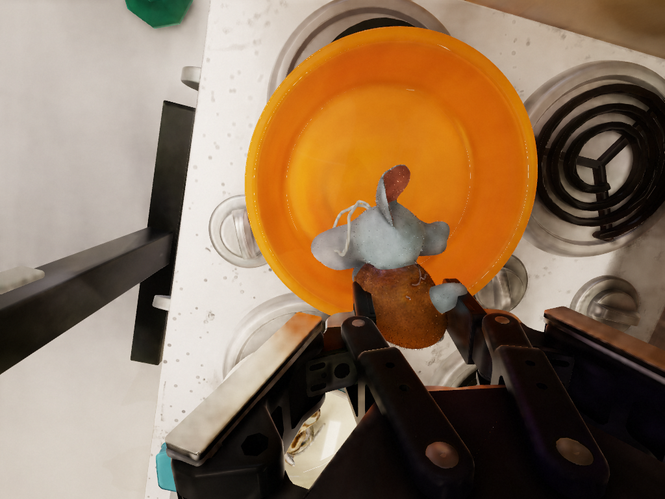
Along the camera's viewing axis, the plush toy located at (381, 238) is 14.2 centimetres out.
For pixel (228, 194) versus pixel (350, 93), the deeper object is pixel (228, 194).
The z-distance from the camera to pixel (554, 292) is 27.6 centimetres.
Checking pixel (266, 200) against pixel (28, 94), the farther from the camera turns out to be pixel (28, 94).
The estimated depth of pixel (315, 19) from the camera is 21.5 centimetres.
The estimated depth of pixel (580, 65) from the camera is 23.5 centimetres.
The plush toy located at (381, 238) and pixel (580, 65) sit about 21.0 centimetres from each other.
